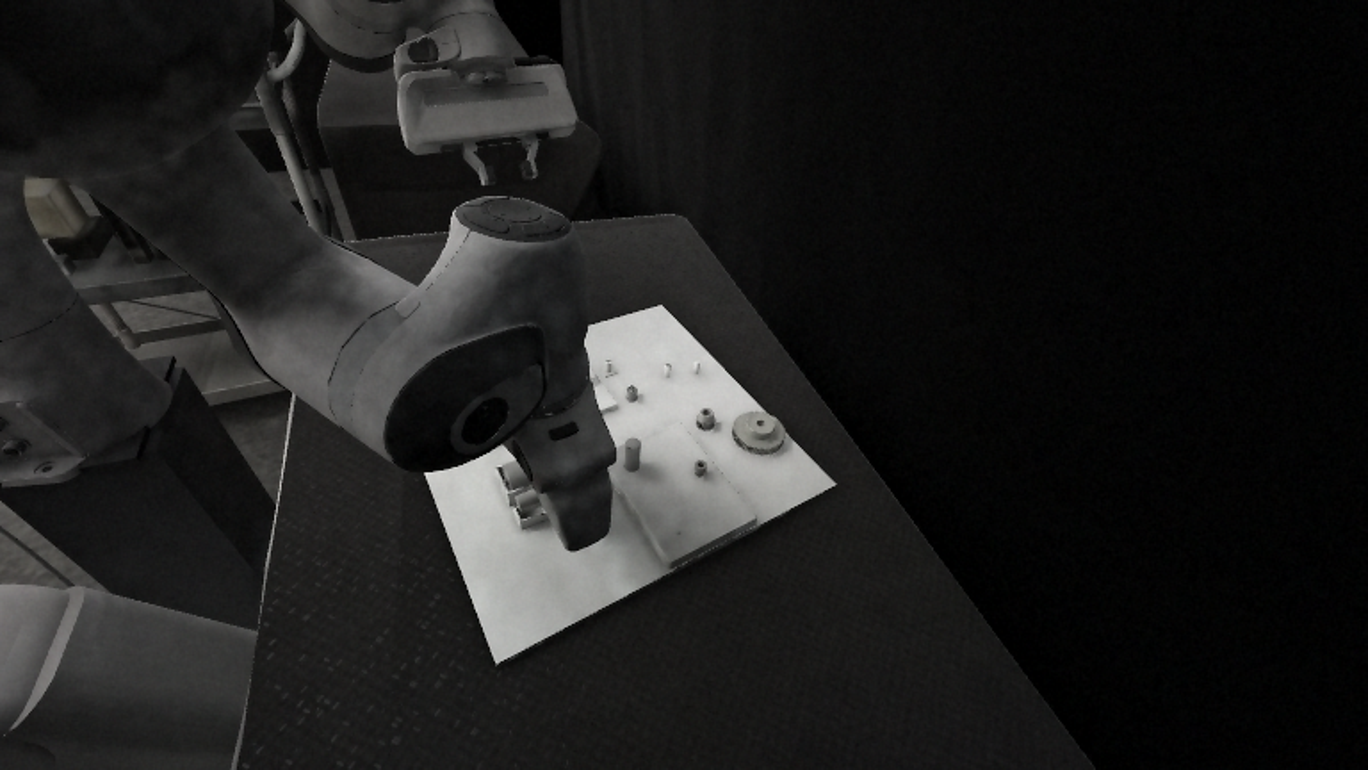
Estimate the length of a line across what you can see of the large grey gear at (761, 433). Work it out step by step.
Real size ≈ 6.0 cm
Edges: (734, 425), (783, 441)
Size in the image = √((783 − 734)² + (441 − 425)²) = 52 px
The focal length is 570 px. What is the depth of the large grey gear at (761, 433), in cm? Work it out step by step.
Depth = focal length × real size ÷ size in the image = 570 × 6.0 ÷ 52 = 65.8 cm
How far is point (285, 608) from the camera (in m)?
0.492
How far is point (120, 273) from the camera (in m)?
1.365
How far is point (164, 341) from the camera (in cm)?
171.2
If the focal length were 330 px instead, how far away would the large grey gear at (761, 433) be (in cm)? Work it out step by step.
Depth = focal length × real size ÷ size in the image = 330 × 6.0 ÷ 52 = 38.1 cm
